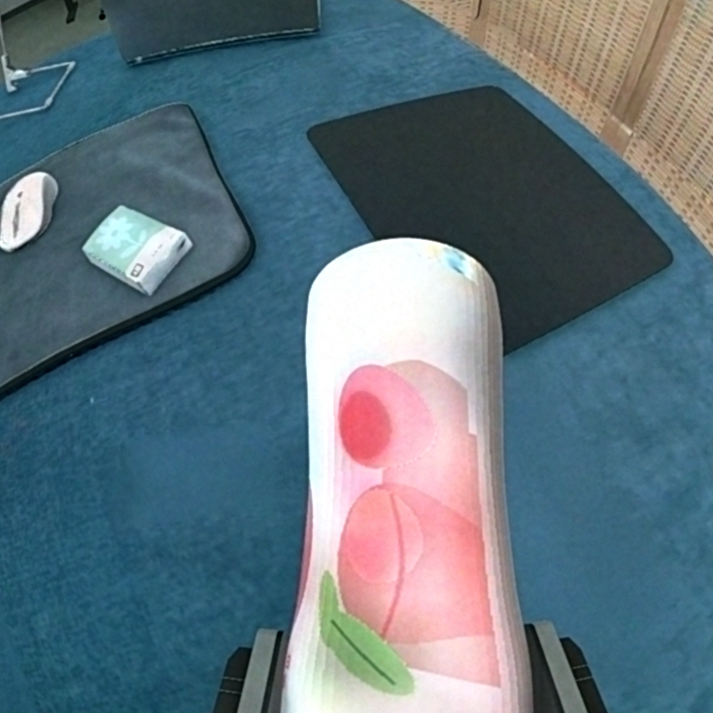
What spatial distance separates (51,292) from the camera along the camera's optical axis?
0.328m

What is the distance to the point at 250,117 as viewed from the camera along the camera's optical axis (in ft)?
1.421

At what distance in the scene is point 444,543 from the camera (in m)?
0.093

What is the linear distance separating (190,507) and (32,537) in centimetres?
12.5

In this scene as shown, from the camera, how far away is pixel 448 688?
0.243 ft

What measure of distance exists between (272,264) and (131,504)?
19.7 centimetres

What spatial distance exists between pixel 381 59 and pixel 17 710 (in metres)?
0.721

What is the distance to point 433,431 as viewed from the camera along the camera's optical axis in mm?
106

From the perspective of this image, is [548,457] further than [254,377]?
No

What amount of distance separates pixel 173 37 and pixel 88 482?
0.569 metres

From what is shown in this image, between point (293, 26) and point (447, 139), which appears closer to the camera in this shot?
point (447, 139)

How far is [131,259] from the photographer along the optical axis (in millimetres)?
315

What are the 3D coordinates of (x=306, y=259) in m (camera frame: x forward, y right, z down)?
(0.340, -0.038, -0.072)

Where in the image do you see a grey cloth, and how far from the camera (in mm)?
(156, 169), 390 mm

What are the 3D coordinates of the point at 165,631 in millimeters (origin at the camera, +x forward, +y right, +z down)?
(223, -112, 162)

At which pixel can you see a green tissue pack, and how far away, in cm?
[151, 243], 32.1 cm

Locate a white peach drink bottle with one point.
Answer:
(441, 662)

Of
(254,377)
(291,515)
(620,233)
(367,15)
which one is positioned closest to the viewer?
(291,515)

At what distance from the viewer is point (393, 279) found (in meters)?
0.124

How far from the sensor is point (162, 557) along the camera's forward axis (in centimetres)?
24.4

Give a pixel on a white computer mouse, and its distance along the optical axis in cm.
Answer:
(30, 213), 34.9 cm
